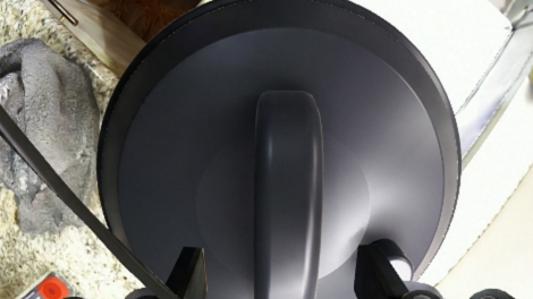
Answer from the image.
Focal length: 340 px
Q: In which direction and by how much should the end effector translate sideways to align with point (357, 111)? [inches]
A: right: 1.8 inches
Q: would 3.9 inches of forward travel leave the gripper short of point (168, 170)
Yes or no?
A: no
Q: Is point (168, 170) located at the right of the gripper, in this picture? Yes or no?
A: no
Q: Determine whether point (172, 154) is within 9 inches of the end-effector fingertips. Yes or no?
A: yes
